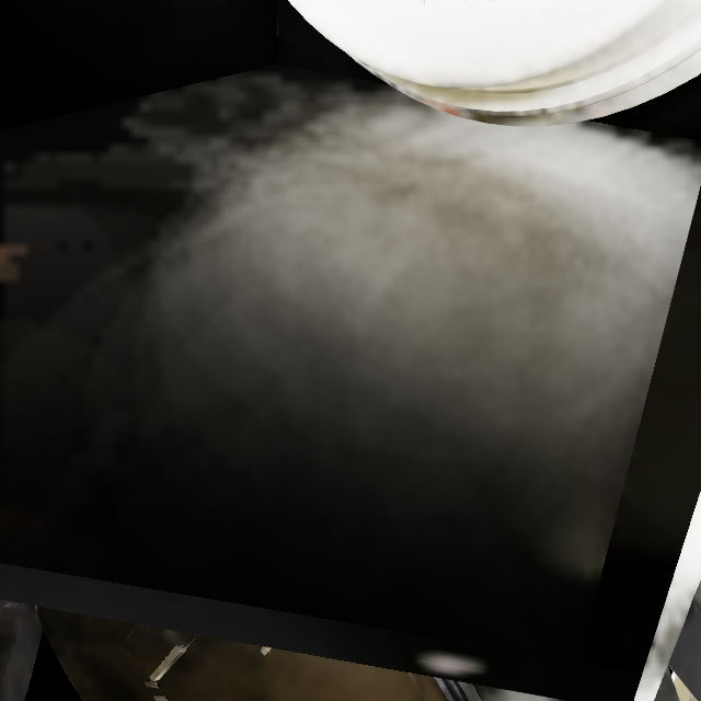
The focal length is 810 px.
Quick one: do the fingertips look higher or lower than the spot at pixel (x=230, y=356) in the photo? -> lower
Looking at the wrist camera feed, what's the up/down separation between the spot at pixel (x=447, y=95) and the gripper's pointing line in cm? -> up: 5.5
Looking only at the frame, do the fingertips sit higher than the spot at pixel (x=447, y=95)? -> no
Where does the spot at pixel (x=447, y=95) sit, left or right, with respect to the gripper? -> right
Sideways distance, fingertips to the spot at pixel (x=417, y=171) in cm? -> right: 1.3
